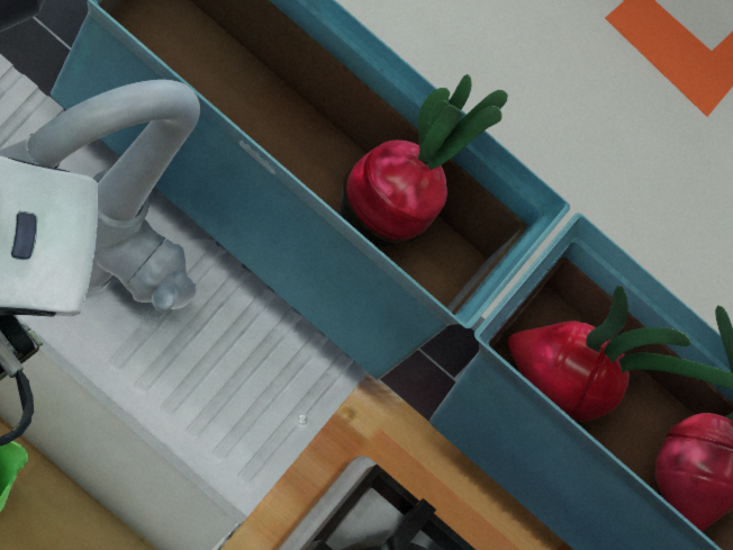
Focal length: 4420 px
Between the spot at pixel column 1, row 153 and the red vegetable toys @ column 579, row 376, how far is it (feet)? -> 1.0 ft
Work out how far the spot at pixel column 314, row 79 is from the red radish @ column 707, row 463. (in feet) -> 0.9 ft
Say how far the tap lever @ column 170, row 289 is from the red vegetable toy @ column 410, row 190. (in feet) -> 0.4 ft
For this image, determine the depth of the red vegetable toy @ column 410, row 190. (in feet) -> 7.4 ft
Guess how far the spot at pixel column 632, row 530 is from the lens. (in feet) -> 7.5 ft
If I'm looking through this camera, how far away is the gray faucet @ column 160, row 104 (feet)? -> 7.1 ft
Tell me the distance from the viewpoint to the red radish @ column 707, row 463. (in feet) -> 7.4 ft
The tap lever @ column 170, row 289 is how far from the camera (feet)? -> 7.5 ft
